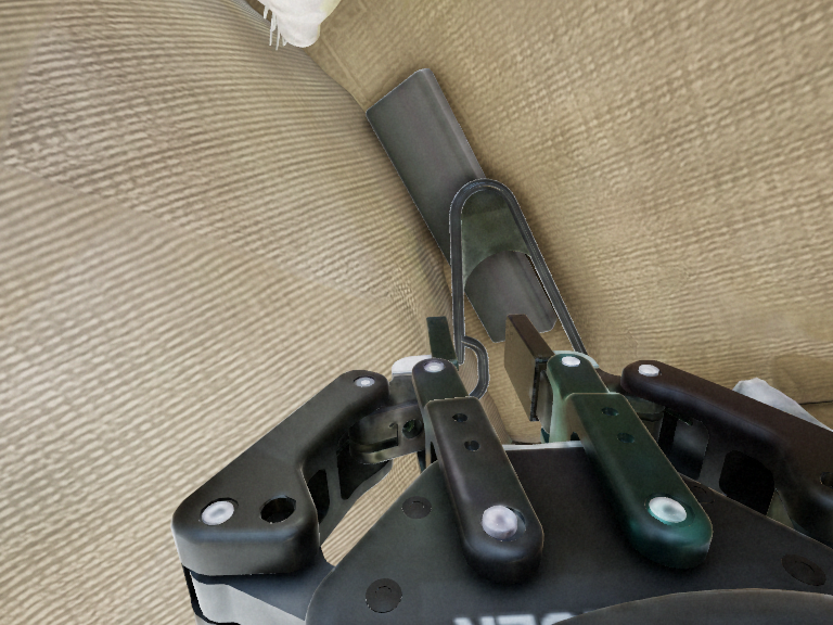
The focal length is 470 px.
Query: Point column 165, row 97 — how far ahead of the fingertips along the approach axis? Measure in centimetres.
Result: approximately 8.6 cm
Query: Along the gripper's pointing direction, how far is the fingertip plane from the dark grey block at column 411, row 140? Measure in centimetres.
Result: approximately 16.0 cm
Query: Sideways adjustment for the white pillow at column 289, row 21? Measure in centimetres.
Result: left 8.0 cm
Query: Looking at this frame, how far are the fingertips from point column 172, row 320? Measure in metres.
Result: approximately 0.131 m
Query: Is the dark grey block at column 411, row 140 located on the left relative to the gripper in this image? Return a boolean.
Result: true
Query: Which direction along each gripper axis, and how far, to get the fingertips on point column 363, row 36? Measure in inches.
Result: left 1.8 in, up 4.9 in and forward 7.2 in
